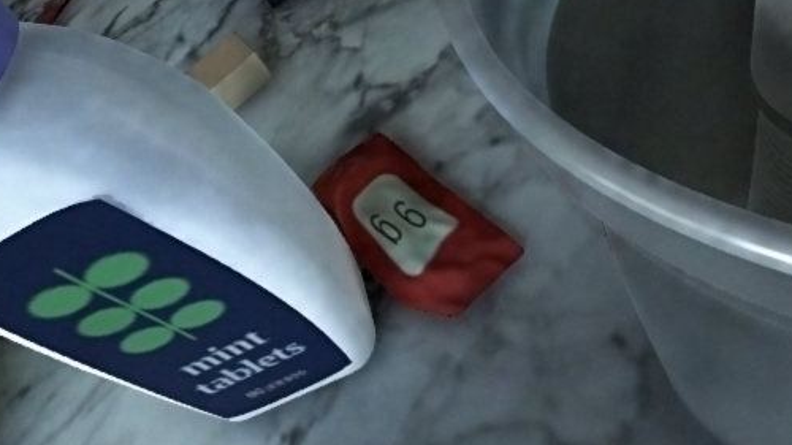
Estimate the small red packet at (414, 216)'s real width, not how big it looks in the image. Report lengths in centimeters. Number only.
3.7
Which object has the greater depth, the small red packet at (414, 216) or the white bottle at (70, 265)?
small red packet
